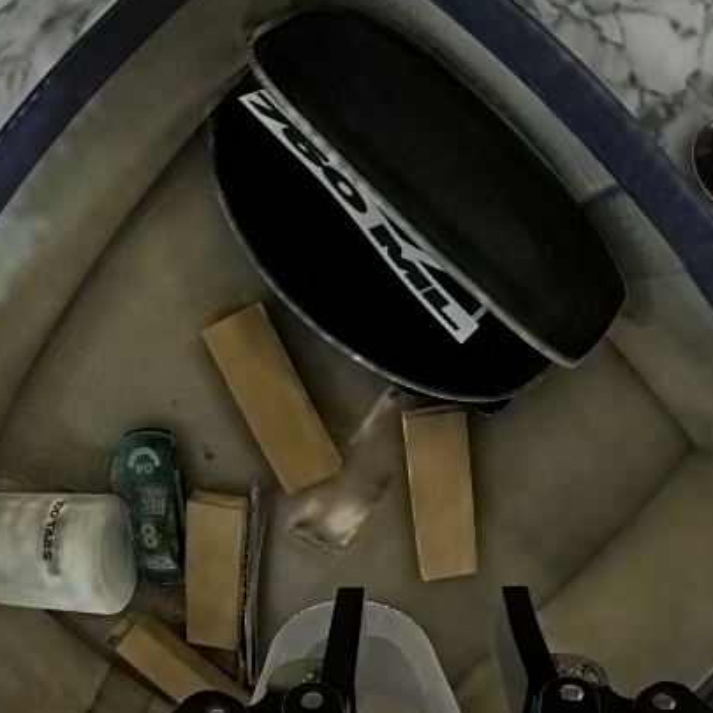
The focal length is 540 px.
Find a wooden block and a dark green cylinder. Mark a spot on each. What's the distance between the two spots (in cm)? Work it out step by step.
Wooden block: pixel (268, 391), depth: about 20.9 cm
Dark green cylinder: pixel (164, 560), depth: about 21.8 cm
Offset across the image: about 9.1 cm
Depth offset = 21.8 - 20.9 = 0.9 cm
Total distance = sqrt(offset across the image^2 + depth offset^2) = sqrt(9.1^2 + 0.9^2) = 9.1 cm
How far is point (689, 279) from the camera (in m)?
0.137
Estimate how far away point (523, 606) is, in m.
0.125
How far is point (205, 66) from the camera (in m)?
0.152
